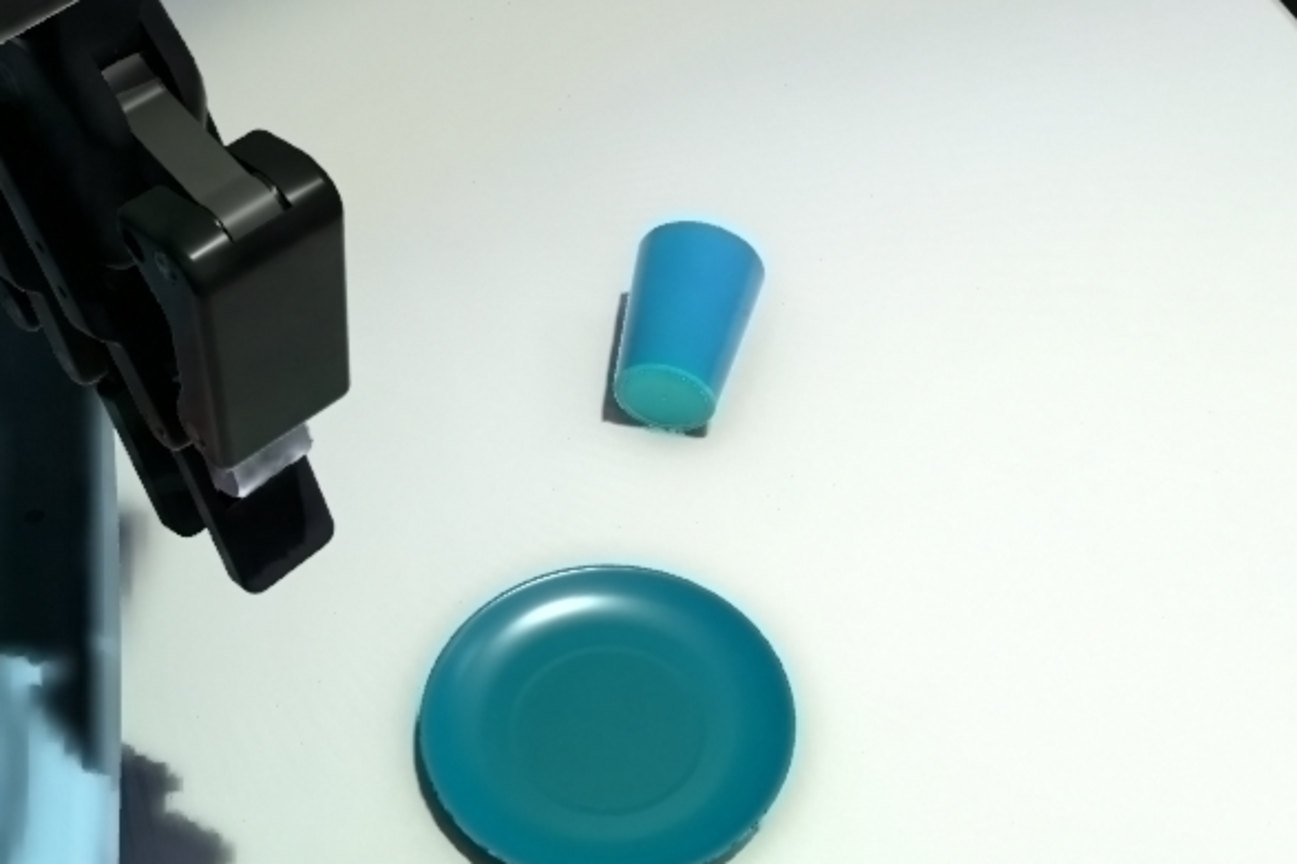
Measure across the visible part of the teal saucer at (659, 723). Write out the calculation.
Actual size: about 9.7 cm
Opposite edges: (419, 725), (794, 725)
Size in the image = 794 - 419 = 375 px
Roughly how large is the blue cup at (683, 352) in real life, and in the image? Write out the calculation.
Actual size: about 6.2 cm
Opposite edges: (668, 428), (709, 223)
Size in the image = sqrt((709 - 668)^2 + (428 - 223)^2) = 209 px
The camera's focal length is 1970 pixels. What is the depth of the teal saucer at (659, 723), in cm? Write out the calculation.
Depth = focal length * actual size / size in the image = 1970 * 9.7 / 375 = 51.0 cm
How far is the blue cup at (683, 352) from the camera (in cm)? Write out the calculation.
Depth = focal length * actual size / size in the image = 1970 * 6.2 / 209 = 58.4 cm
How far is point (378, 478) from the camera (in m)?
0.576
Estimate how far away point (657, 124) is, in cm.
68.2
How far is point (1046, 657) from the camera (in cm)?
53.3
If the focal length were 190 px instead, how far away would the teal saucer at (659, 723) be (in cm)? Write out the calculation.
Depth = focal length * actual size / size in the image = 190 * 9.7 / 375 = 4.9 cm
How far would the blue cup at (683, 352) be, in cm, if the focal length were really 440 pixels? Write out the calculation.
Depth = focal length * actual size / size in the image = 440 * 6.2 / 209 = 13.1 cm
